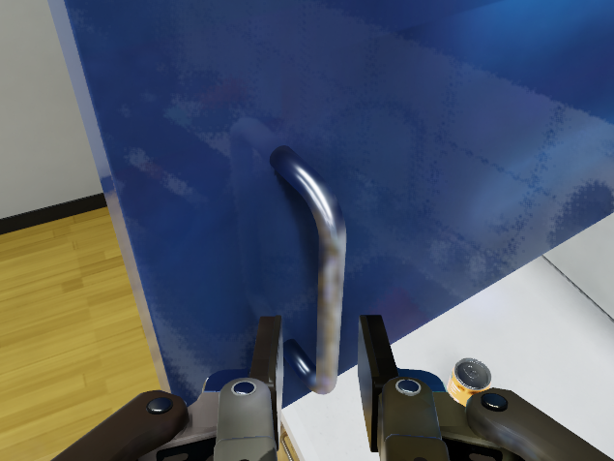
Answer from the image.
viewer distance to pixel column 306, row 311 ... 0.240 m
nearer item, pixel column 158, row 340 vs pixel column 588, row 58 ... Pixel column 158, row 340
depth of pixel column 213, row 409 ... 0.134 m
pixel column 433, row 46 depth ... 0.189 m
distance camera to pixel column 154, row 297 ... 0.183 m
pixel column 116, row 356 distance from lens ... 1.991 m
pixel column 158, row 340 to pixel column 306, row 311 straight line ... 0.067 m
